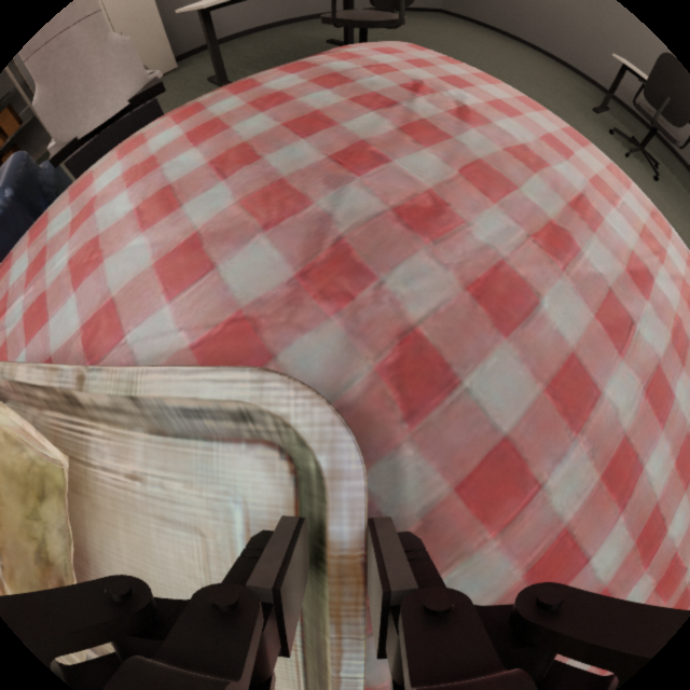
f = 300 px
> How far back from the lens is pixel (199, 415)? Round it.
9 cm
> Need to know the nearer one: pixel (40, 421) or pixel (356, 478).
pixel (356, 478)
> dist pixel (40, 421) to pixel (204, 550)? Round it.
12 cm
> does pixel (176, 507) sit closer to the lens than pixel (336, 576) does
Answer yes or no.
no
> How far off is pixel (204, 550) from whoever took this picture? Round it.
8 cm
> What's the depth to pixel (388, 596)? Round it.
4 cm
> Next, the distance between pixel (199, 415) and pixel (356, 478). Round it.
5 cm
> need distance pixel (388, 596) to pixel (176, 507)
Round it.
9 cm
